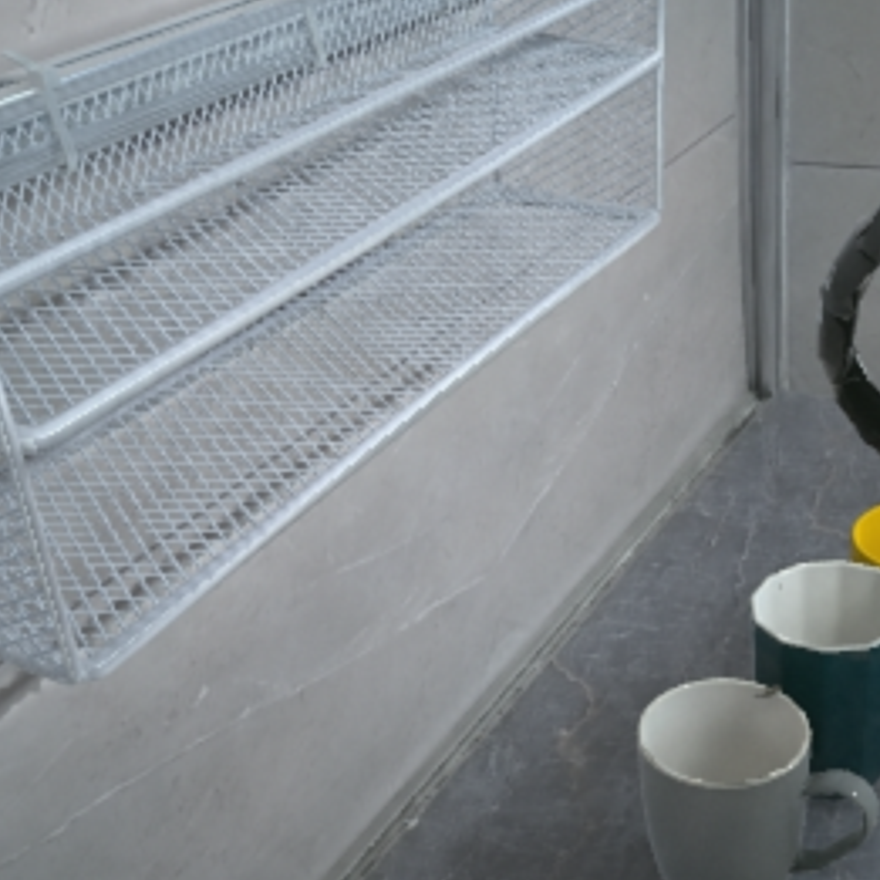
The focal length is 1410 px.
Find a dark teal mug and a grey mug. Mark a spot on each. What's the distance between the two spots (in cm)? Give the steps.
Dark teal mug: pixel (858, 716), depth ≈ 72.0 cm
Grey mug: pixel (729, 820), depth ≈ 64.5 cm
Difference across the image ≈ 8.4 cm
Depth difference = 72.0 − 64.5 = 7.5 cm
Straight-line distance = √(difference across the image² + depth difference²) = √(8.4² + 7.5²) = 11.3 cm
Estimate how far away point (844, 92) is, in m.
1.115
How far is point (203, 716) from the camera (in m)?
0.669
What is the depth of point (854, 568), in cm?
76.0
